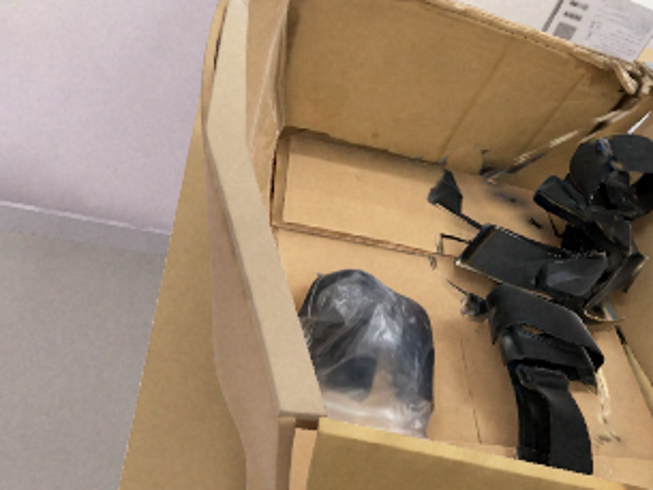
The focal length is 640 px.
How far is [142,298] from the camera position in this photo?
1.379 metres

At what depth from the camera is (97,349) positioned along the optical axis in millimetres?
1265

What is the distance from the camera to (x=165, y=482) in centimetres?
34.9

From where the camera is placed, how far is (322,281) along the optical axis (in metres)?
0.422

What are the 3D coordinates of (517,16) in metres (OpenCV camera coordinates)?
(0.219, -0.256, 0.721)

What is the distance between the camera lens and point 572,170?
52.3cm

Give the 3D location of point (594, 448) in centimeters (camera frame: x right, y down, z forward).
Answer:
(19.0, 14.4, 42.2)

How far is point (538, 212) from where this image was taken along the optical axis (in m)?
0.603

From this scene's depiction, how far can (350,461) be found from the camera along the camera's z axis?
0.694 ft

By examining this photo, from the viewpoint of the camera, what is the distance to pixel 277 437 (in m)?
0.211
